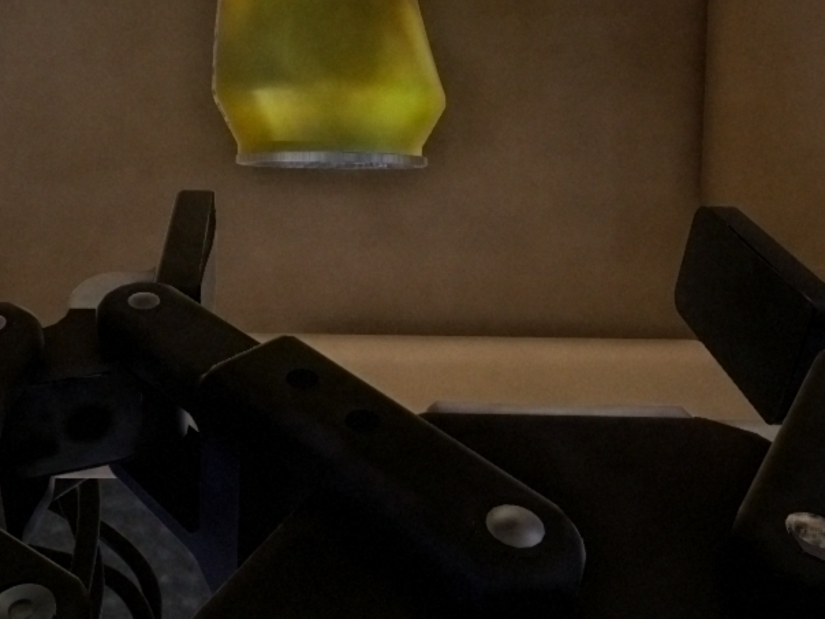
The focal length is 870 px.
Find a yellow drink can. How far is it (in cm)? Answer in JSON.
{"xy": [369, 73], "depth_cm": 22.1}
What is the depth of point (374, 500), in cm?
7.7
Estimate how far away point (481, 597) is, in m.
0.07
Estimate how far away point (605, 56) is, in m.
0.29
